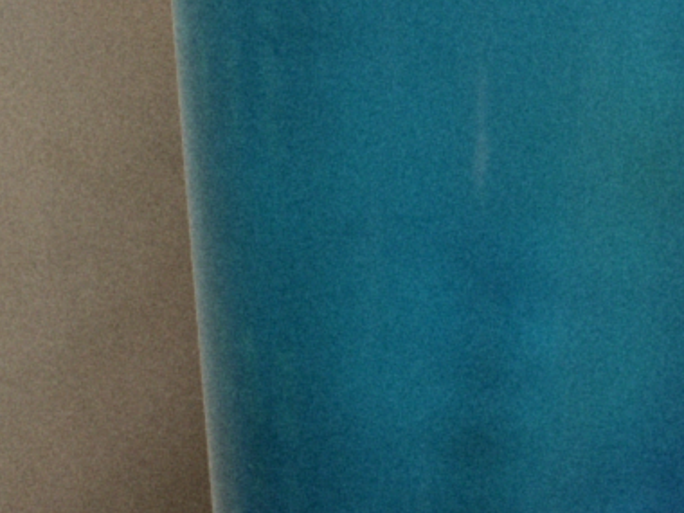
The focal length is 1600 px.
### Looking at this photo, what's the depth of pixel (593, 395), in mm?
Roughly 103 mm from the viewpoint.

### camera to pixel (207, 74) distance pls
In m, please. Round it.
It's roughly 0.11 m from the lens.

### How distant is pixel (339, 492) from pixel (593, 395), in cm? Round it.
It's about 2 cm.

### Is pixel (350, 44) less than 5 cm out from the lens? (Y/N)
N

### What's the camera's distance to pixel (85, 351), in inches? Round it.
I'd estimate 8 in.

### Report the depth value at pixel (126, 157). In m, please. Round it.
About 0.19 m.

